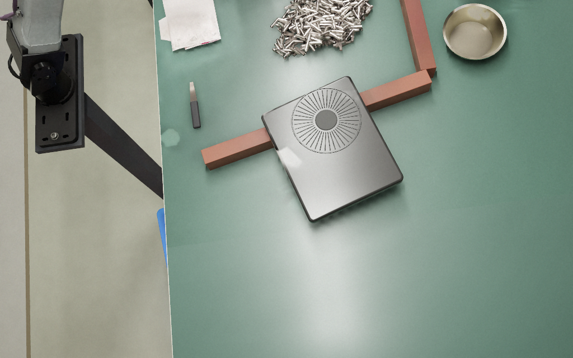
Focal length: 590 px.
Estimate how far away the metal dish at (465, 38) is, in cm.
92.2
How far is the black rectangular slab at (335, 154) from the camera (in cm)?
93.1
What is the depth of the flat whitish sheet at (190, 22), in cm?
107.6
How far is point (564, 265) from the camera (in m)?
0.855
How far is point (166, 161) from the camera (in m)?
0.962
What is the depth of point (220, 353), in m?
0.867
